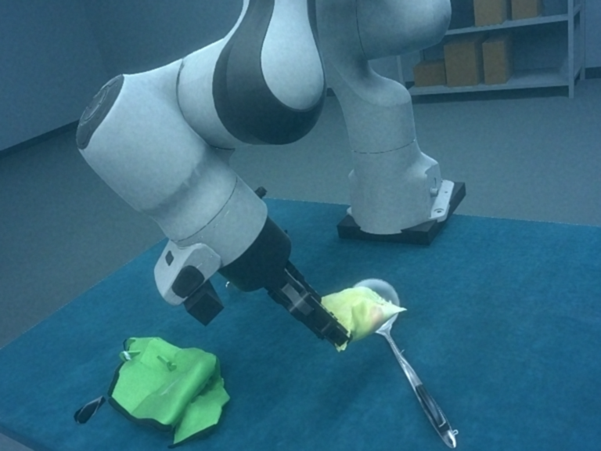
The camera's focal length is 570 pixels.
If I'm looking through this camera, how far away is the lime green cloth seen at <168, 370>? Reply in plain English.
About 75.5 cm from the camera.
If I'm looking through this camera, how far away is the silver ladle seen at <424, 399>? Reply in plain English.
About 61.8 cm from the camera.
If I'm looking through this camera, how far away is the point at <80, 304>? Reply in plain English.
About 101.4 cm from the camera.
If I'm looking through this camera, how far away is the point at <530, 226>? Reply in plain English.
About 93.4 cm from the camera.
If I'm looking through this camera, how far away is the point at <599, 446>? Reply in plain English.
About 53.6 cm from the camera.
If I'm looking through this camera, how far away is the point at <211, 427>? Reply in plain English.
About 65.0 cm from the camera.
